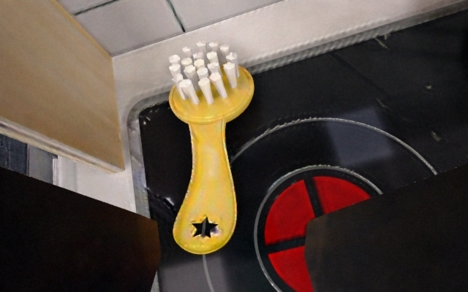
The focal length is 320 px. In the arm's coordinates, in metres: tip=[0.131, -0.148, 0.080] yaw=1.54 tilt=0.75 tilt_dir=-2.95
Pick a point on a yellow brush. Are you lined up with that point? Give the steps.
Yellow brush: pixel (211, 182)
Going straight down, the gripper lands at: (259, 242)
Error right in the image ≈ -0.020 m
Error up in the image ≈ 0.025 m
Image right, in the arm's axes = (cos(yaw), sin(yaw)) = (cos(1.54), sin(1.54)) = (0.031, 1.000)
Image up, in the arm's axes = (-sin(yaw), cos(yaw)) = (-1.000, 0.031)
Move = error right × image right + error up × image up = -0.020 × (0.031, 1.000) + 0.025 × (-1.000, 0.031) = (-0.026, -0.019) m
New position = tip + move = (0.131, -0.148) + (-0.026, -0.019) = (0.105, -0.167) m
Length of the move = √((-0.026)² + (-0.019)²) = 0.032 m
Lined up (within 0.02 m)? 0.032 ≥ 0.02, so no
